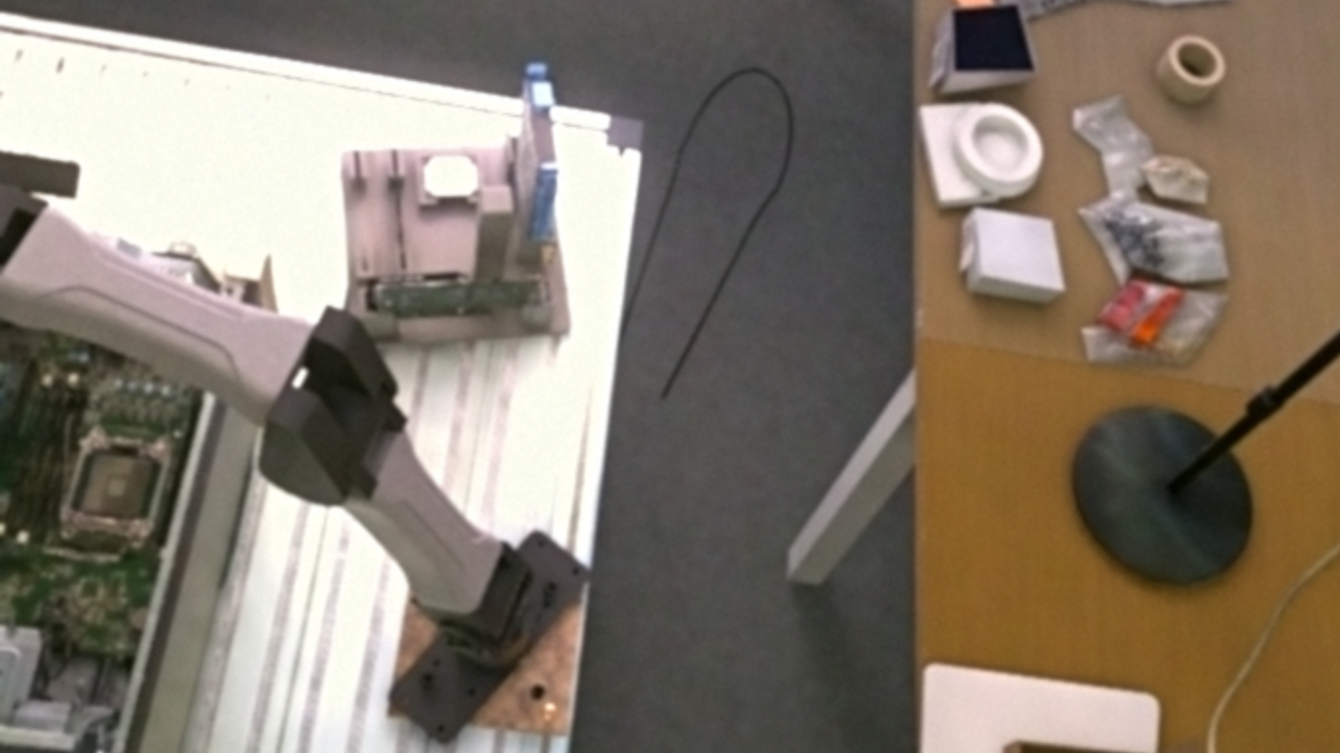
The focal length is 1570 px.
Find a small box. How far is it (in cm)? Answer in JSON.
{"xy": [964, 34], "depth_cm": 186.1}
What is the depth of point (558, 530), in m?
1.444
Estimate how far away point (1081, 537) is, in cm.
163.6
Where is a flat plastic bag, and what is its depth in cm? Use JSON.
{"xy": [1103, 123], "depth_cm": 188.1}
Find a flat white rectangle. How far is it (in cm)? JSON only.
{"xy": [968, 708], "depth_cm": 151.6}
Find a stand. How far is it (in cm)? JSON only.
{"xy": [1144, 508], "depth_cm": 164.3}
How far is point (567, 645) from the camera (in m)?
1.385
